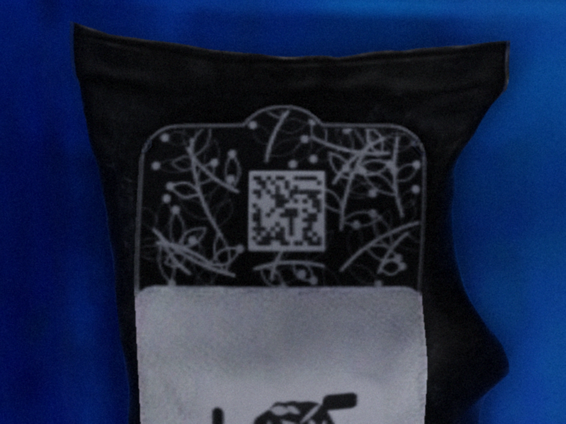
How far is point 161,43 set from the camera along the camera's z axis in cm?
10.9

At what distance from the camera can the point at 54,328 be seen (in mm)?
150

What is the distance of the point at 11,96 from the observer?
0.134 m

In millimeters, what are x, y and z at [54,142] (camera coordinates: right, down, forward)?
(-57, -17, 146)

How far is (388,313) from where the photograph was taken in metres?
0.109

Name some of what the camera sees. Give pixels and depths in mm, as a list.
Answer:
- black packet (315, 180): 107 mm

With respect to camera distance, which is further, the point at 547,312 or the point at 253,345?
the point at 547,312

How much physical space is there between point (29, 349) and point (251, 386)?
67mm

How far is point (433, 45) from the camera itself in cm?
12.8

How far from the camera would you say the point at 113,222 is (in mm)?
113

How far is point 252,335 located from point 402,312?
28mm

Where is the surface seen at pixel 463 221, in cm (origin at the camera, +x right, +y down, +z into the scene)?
(4.1, 0.2, 13.1)

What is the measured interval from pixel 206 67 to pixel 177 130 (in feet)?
0.043

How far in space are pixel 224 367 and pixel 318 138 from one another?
4.5 cm

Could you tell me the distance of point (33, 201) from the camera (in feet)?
0.466

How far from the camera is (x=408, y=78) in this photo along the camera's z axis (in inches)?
4.30

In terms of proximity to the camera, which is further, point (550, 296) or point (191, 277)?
point (550, 296)
